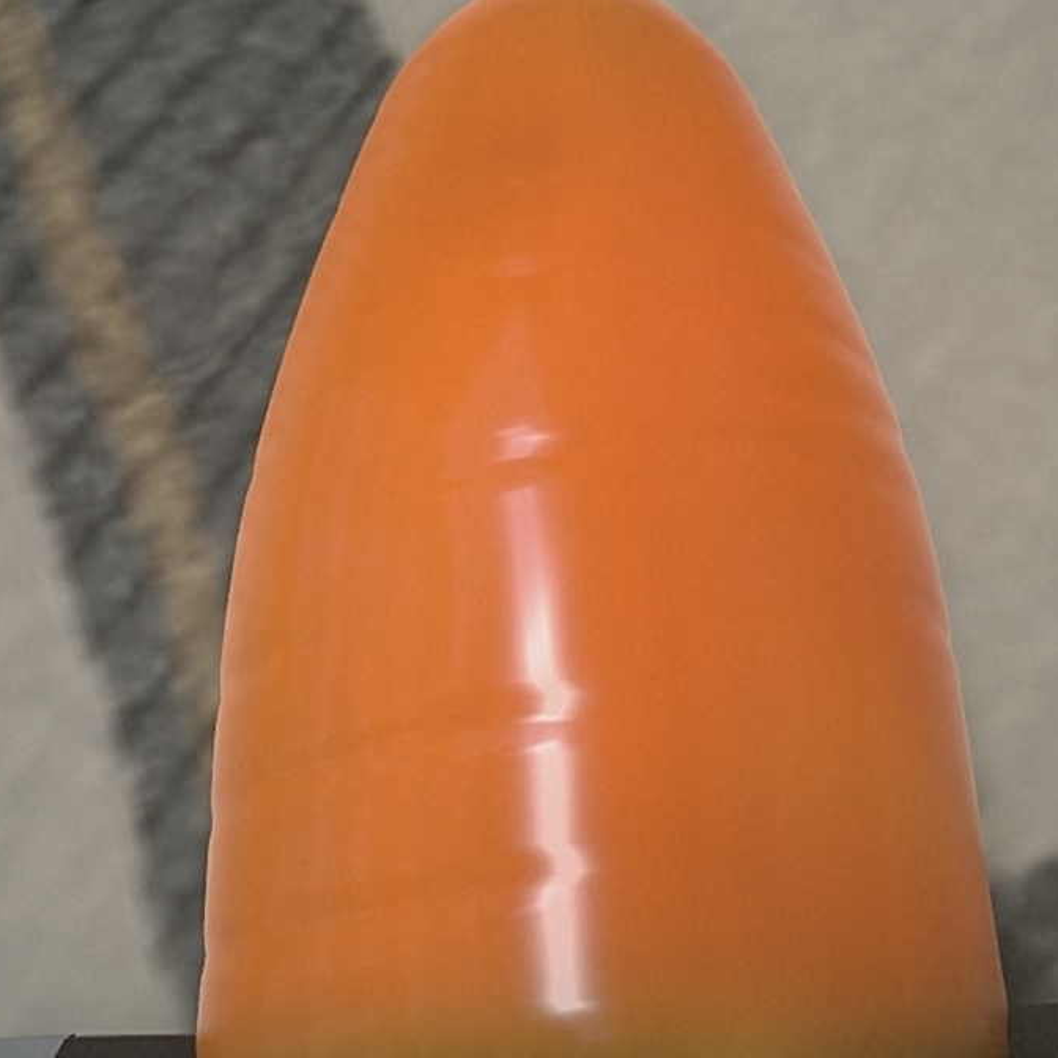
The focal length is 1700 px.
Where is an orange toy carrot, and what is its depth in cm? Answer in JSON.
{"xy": [561, 751], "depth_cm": 6.9}
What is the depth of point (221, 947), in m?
0.08
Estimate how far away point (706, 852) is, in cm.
6.8
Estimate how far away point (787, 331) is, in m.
0.08
